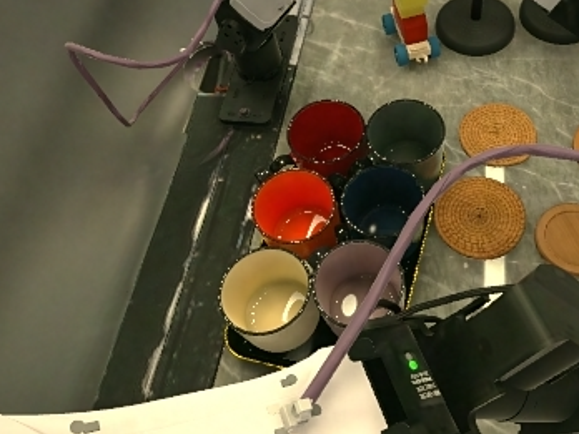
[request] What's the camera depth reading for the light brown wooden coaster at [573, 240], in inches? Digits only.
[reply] 23.9
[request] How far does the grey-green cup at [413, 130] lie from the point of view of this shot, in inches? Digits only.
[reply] 26.8
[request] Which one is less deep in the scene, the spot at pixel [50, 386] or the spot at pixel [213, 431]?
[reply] spot at pixel [213, 431]
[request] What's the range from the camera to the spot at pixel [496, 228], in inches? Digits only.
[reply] 25.0
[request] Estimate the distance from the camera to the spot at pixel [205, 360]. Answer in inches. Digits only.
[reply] 25.5
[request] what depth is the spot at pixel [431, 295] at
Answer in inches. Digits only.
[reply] 24.6
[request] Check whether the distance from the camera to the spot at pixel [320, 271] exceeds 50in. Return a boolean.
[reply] False
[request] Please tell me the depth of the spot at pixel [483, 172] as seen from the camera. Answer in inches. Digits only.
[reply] 26.7
